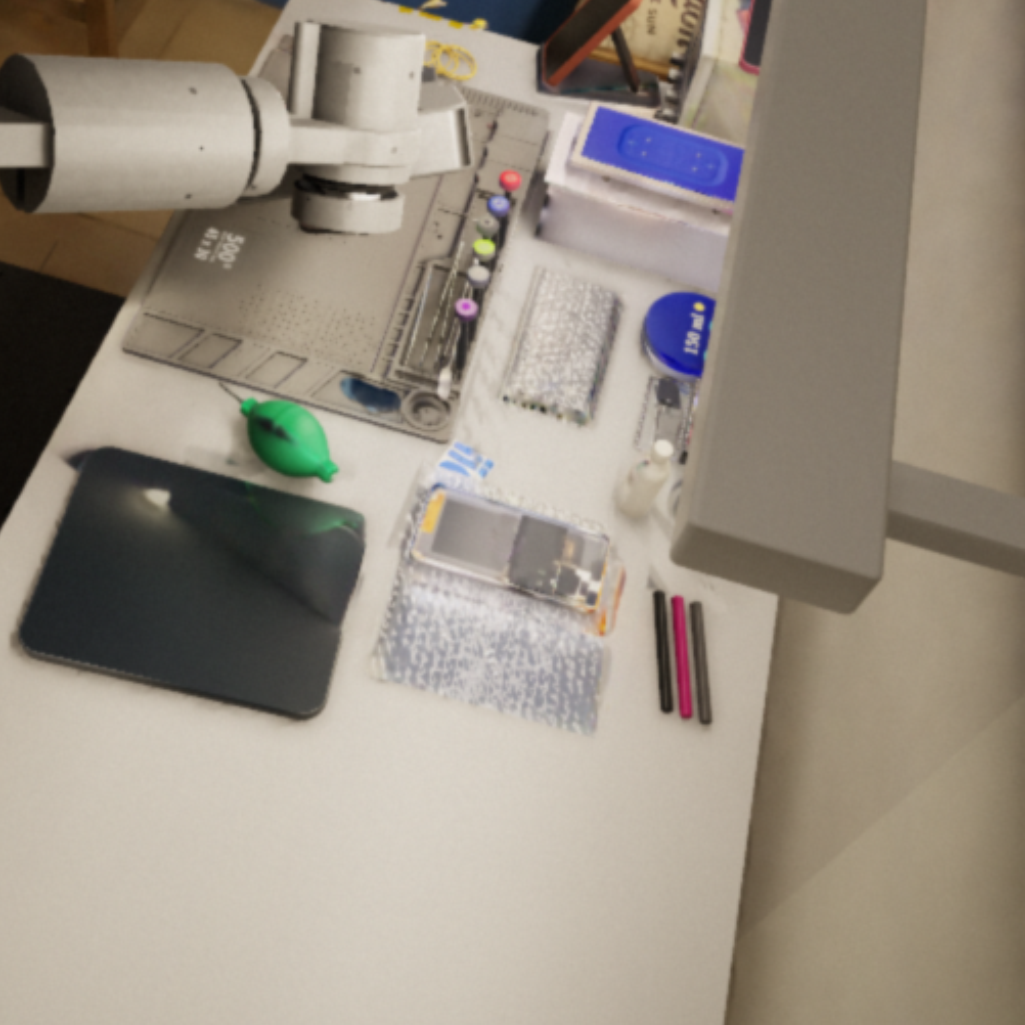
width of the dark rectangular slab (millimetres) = 242
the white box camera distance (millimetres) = 1322
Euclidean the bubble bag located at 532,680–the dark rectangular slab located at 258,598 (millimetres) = 227
